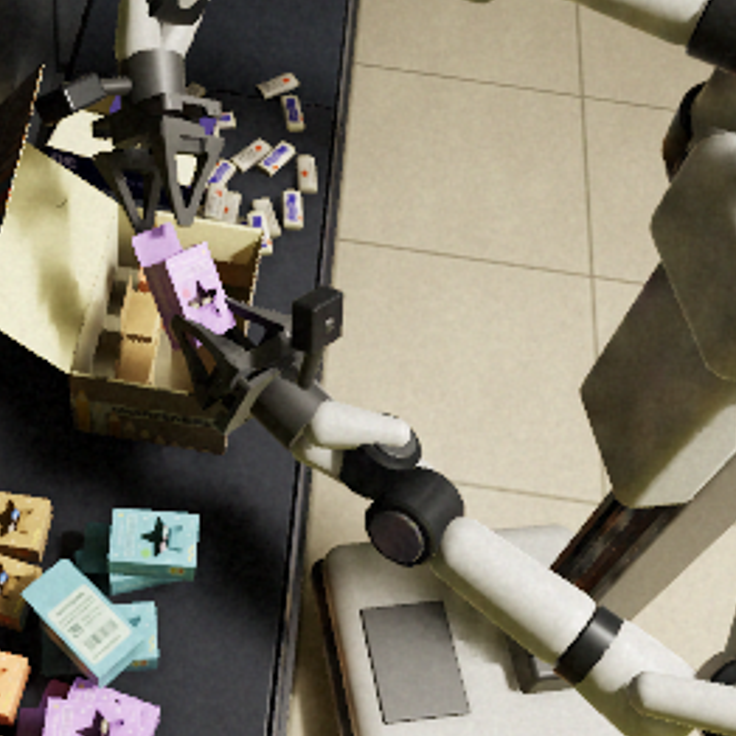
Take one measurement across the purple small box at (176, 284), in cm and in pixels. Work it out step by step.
Actual span ~ 5.9 cm
Endpoints: (152, 294), (216, 270)
Apparent span = sqrt((216 - 152)**2 + (294 - 270)**2) = 68 px
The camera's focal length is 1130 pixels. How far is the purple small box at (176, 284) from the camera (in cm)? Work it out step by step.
Distance = focal length * actual span / apparent span = 1130 * 5.9 / 68 = 98.0 cm
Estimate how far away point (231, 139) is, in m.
1.336
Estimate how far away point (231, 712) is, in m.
0.983
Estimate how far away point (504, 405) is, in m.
2.431
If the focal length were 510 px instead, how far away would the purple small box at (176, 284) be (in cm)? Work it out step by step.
Distance = focal length * actual span / apparent span = 510 * 5.9 / 68 = 44.2 cm
